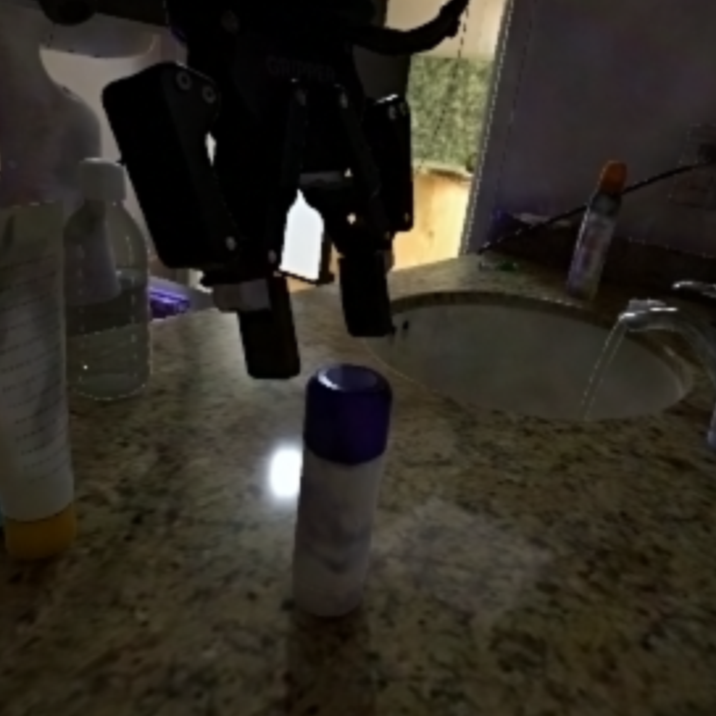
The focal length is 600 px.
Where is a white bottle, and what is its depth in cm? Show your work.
Pixel: (340, 575)
Edges: (294, 527), (370, 537)
Size in pixels = √((370 − 294)² + (537 − 527)²) = 77 px
Real size ≈ 3.4 cm
Distance from the camera = focal length × real size ÷ size in pixels = 600 × 3.4 ÷ 77 = 26.5 cm
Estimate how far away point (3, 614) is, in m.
0.257
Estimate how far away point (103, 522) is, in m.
0.318
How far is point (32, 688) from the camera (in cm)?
22.8
